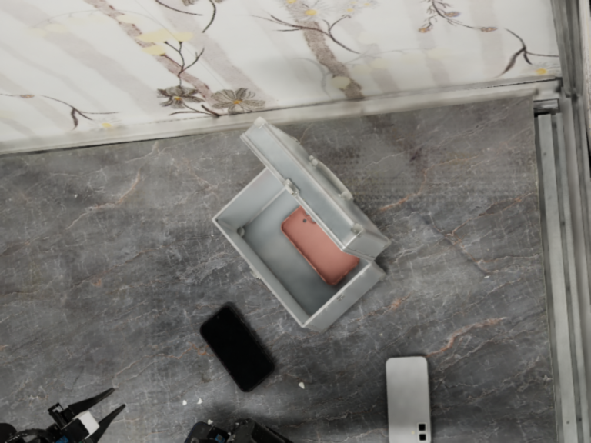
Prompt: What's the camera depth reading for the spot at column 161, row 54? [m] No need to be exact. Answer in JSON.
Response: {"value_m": 1.6}

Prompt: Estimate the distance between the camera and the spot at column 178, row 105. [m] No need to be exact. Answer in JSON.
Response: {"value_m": 1.8}

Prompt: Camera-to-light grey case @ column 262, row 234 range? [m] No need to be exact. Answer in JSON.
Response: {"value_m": 1.7}

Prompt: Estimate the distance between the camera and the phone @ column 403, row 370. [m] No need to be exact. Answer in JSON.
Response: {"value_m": 1.6}

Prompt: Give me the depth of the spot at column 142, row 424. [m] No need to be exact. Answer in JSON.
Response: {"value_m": 1.7}

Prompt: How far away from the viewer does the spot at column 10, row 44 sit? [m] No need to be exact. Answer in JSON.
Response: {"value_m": 1.6}

